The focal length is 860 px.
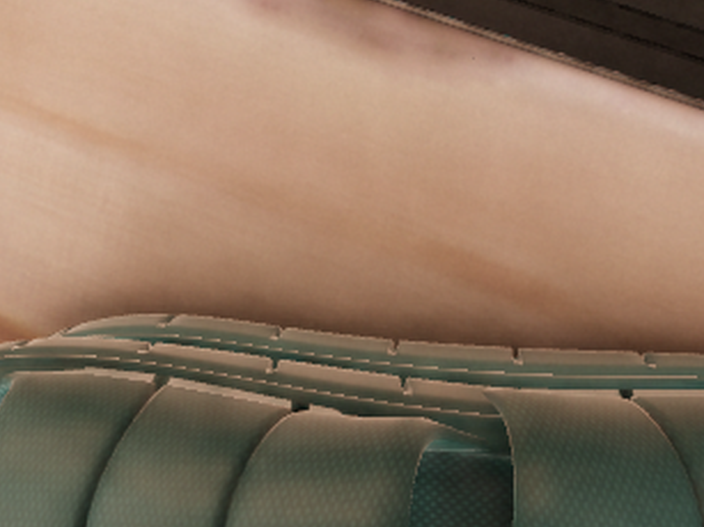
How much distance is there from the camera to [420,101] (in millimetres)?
187

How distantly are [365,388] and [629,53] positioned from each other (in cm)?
8.6

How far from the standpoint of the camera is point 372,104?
18.8 cm

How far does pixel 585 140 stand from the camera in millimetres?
184

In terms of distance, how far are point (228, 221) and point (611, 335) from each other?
89 mm

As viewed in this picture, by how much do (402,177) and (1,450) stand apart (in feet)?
0.329

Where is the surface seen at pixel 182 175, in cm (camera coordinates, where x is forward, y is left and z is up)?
(19.9, 4.0, 2.1)

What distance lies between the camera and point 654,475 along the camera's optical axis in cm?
14.4

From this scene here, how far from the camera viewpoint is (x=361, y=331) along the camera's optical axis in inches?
7.99

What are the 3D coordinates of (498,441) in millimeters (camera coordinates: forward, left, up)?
(151, -25, -30)

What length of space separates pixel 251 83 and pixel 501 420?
0.296 feet

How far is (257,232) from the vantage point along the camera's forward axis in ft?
0.656

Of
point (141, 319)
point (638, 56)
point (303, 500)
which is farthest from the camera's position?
point (141, 319)

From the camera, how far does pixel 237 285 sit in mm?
204

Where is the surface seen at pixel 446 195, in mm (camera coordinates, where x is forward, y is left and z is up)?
(191, -20, 15)

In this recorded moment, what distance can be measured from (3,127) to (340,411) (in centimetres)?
11.3

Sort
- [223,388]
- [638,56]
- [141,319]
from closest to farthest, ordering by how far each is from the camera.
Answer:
[223,388], [638,56], [141,319]

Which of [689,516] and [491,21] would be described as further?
[491,21]

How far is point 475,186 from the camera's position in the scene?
0.623ft

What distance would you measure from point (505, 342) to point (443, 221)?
0.031m

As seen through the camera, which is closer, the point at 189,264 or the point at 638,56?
the point at 638,56

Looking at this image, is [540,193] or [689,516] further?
[540,193]

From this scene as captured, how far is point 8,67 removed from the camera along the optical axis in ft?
0.649
